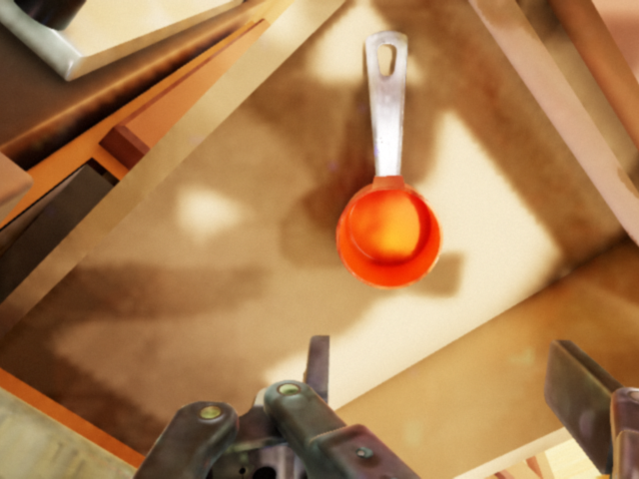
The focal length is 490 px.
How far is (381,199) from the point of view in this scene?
269 mm

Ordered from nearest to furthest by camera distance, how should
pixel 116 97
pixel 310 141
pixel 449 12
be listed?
1. pixel 449 12
2. pixel 310 141
3. pixel 116 97

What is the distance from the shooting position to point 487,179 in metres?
0.264

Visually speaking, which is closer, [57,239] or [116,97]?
[57,239]

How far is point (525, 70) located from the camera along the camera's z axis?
8.21 inches

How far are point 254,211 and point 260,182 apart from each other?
1.9cm

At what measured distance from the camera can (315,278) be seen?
30.4 cm

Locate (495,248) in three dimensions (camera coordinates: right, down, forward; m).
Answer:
(0.105, 0.006, 0.286)

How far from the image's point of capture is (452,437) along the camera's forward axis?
0.888 feet

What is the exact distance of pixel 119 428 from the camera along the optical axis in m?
0.388

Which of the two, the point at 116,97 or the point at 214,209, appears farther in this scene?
the point at 116,97

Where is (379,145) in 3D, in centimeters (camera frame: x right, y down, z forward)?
(2.9, -4.5, 23.1)

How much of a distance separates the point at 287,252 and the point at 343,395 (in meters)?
0.128

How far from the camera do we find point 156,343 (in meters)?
0.340

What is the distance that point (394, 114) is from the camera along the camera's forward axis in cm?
22.8

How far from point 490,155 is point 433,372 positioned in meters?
0.146

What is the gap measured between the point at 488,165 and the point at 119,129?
220 mm
